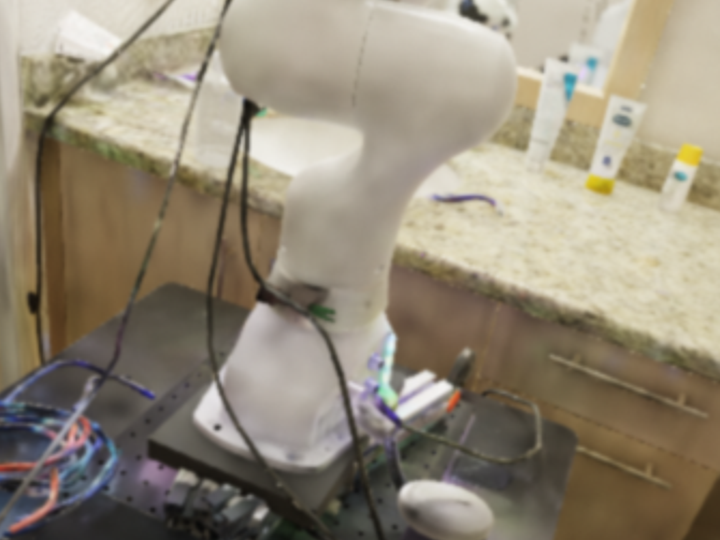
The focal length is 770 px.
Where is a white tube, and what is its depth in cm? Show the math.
Position in the image: (615, 138)
Endpoints: (606, 178), (629, 99)
Size in pixels = sqrt((629 - 606)**2 + (178 - 99)**2) = 82 px
Real size ~ 13.5 cm
Depth = focal length * real size / size in pixels = 770 * 13.5 / 82 = 126.8 cm
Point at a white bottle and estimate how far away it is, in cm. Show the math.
Position in the image: (680, 192)
Endpoints: (666, 212), (685, 163)
Size in pixels = sqrt((685 - 666)**2 + (212 - 163)**2) = 53 px
Real size ~ 8.7 cm
Depth = focal length * real size / size in pixels = 770 * 8.7 / 53 = 126.4 cm
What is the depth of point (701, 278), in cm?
112.7
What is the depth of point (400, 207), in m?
0.70
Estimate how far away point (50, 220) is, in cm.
137.8
